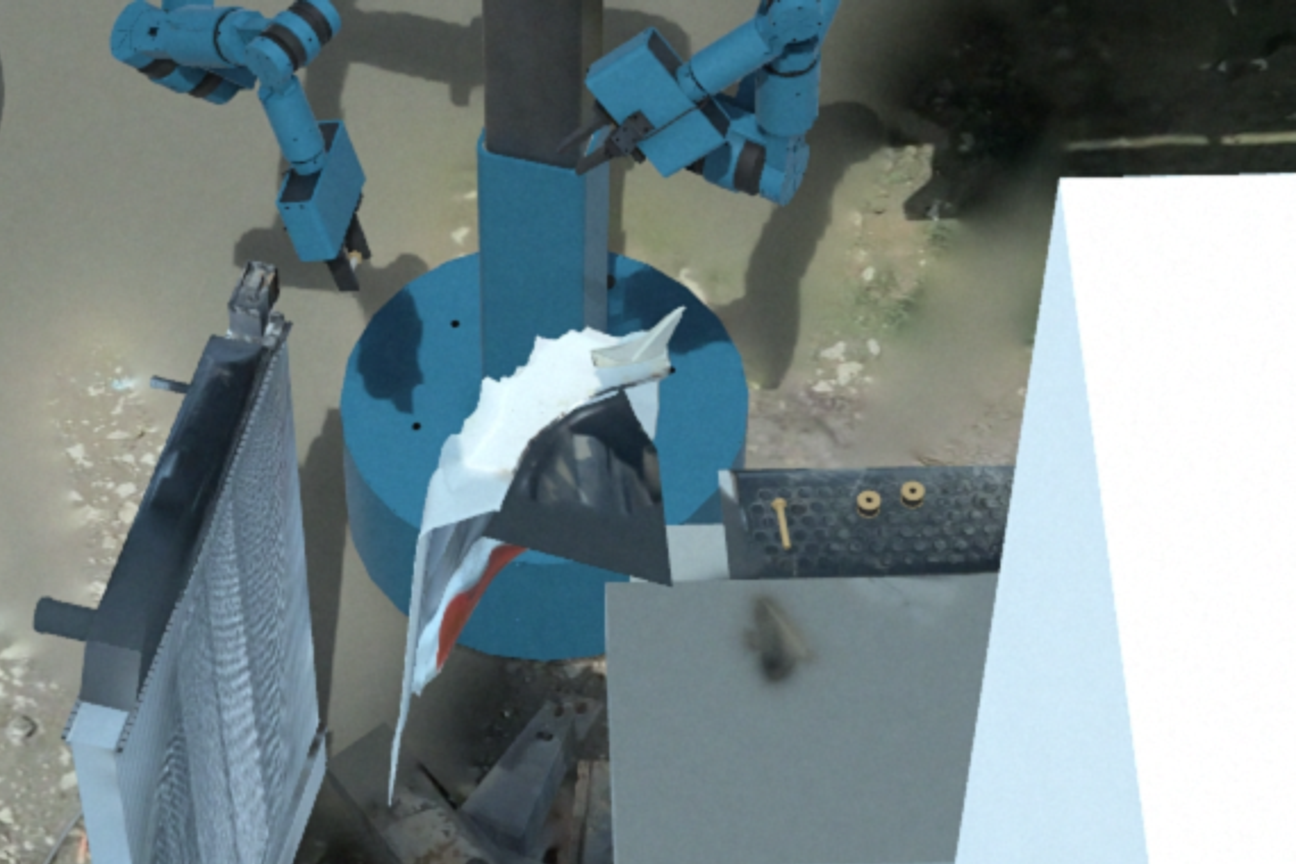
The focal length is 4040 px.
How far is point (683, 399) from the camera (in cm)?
550.4
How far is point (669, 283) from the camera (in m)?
5.627
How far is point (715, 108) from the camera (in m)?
4.279
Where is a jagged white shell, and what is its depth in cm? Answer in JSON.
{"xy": [533, 389], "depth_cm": 438.0}
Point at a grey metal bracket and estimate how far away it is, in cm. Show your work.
Position in the image: (508, 790)
Edges: (498, 760), (556, 789)
Apparent span = √((556 − 498)² + (789 − 760)²) = 65 px
True span ≈ 9.1 cm
Distance from the camera = focal length × true span / apparent span = 4040 × 9.1 / 65 = 565.6 cm
